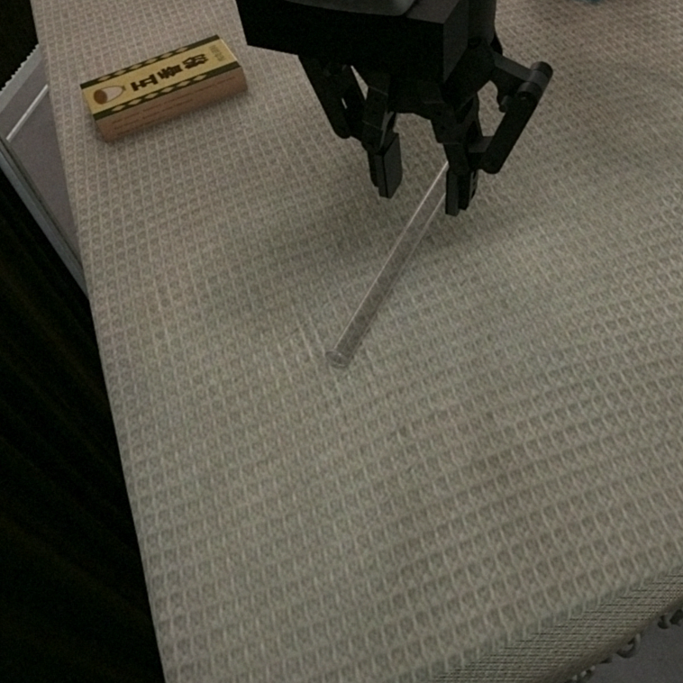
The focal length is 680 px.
**the depth at point 261,135?**
Roughly 53.8 cm.

**Which sits further from the lens, point 236,280 or point 217,461?**
Point 236,280 is farther.

**Answer this for the image: point 316,162 closer to the camera than the clear thin tube at pixel 367,306? (yes/no)**
no

**Who's farther from the camera here, point 575,158 or point 669,335?**
point 575,158

**From the camera, how far is point 192,606?**
About 33.5 cm.

